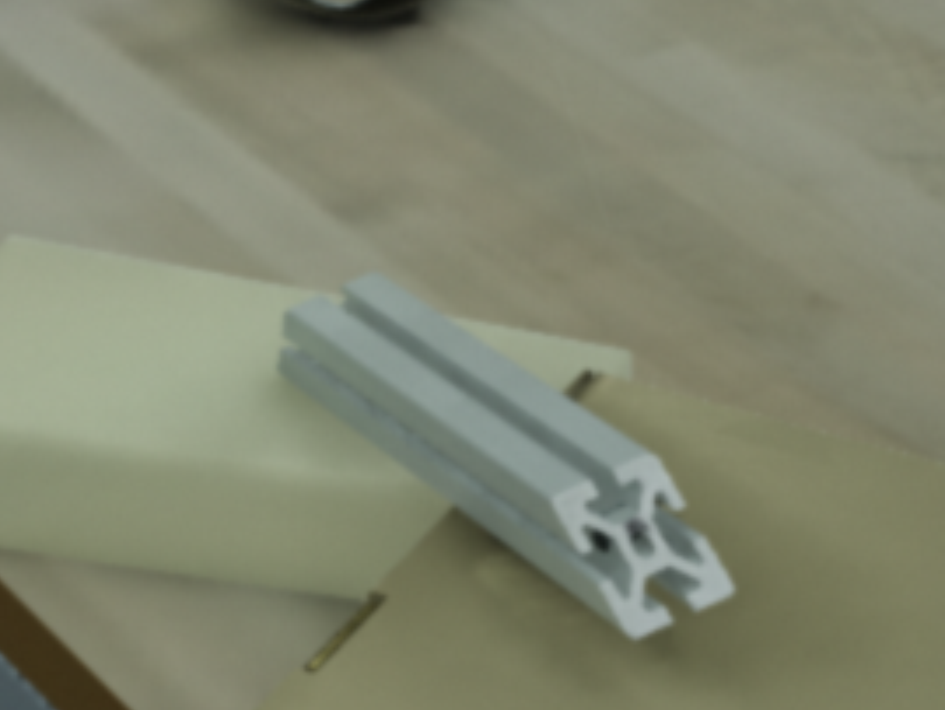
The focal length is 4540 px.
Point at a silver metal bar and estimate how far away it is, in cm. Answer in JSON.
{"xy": [491, 442], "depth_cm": 147.2}
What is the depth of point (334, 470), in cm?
161.0
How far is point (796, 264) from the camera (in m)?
1.82
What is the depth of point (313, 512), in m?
1.62
